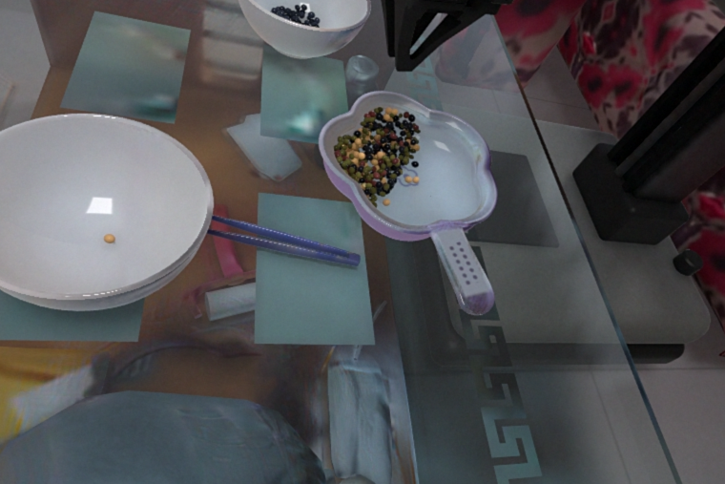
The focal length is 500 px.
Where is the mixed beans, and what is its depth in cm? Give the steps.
Location: (386, 163)
Opposite edges: (361, 122), (402, 170)
Apparent size = √((402 - 361)² + (170 - 122)²) = 63 px
Physical size ≈ 5.3 cm
Depth = focal length × physical size / apparent size = 500 × 5.3 / 63 = 42.1 cm
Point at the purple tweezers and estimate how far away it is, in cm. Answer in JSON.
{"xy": [268, 244], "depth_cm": 34.2}
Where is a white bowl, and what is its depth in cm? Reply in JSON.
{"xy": [116, 175], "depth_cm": 31.5}
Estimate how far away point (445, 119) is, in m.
0.447
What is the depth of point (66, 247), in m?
0.294
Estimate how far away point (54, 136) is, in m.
0.289
